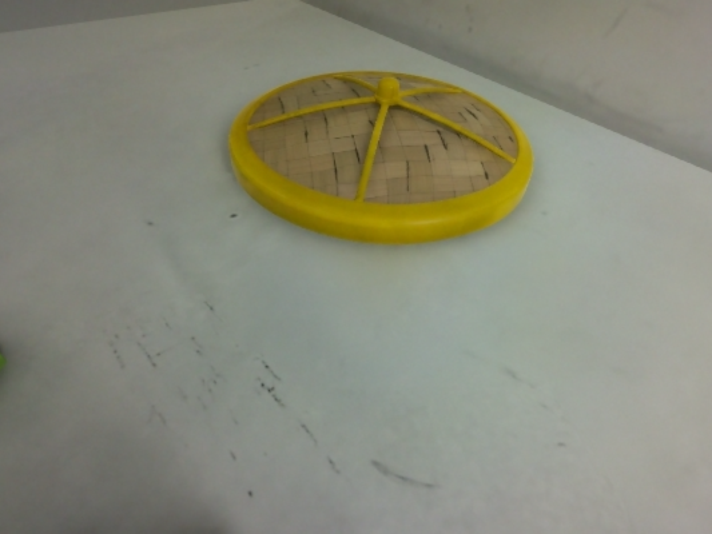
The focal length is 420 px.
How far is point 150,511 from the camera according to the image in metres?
0.14

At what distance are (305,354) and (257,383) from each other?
0.079 feet

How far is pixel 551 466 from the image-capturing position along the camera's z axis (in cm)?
15.7

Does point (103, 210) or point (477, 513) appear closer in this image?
point (477, 513)

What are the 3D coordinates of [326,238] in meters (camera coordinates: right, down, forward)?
(-0.017, -0.017, 0.246)

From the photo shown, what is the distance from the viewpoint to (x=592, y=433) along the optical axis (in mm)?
167

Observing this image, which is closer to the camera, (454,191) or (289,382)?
(289,382)

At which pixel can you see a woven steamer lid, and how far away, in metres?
(401, 127), 0.283 metres

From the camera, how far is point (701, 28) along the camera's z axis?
0.30 metres

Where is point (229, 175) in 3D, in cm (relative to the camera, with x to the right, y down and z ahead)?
(-8.6, -6.2, 28.7)

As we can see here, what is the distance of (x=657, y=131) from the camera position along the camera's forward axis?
34.6 centimetres

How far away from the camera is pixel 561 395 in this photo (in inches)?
7.03

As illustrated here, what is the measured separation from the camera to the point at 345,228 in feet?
0.78

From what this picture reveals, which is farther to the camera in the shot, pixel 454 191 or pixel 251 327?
pixel 454 191

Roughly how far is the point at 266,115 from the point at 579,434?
0.911ft

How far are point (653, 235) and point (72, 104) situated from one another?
1.457ft

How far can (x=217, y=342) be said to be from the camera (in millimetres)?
193

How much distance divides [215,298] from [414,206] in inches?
4.64
